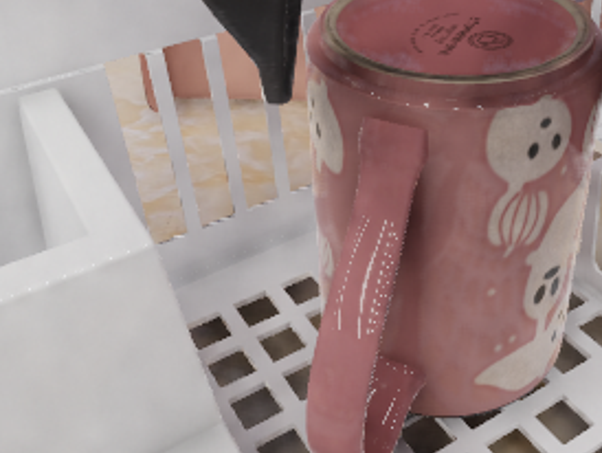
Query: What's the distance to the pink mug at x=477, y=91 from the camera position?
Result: 0.177 metres.
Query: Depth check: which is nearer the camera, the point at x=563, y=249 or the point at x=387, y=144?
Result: The point at x=387, y=144.
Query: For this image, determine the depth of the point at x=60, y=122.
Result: 0.231 metres.
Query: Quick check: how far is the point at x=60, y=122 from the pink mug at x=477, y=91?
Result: 0.127 metres.
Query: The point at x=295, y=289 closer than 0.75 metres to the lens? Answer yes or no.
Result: Yes.
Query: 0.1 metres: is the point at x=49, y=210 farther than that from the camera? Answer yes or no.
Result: Yes.
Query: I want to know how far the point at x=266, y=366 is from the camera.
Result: 0.272 metres.
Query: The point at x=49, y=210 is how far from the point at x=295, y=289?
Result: 0.115 metres.
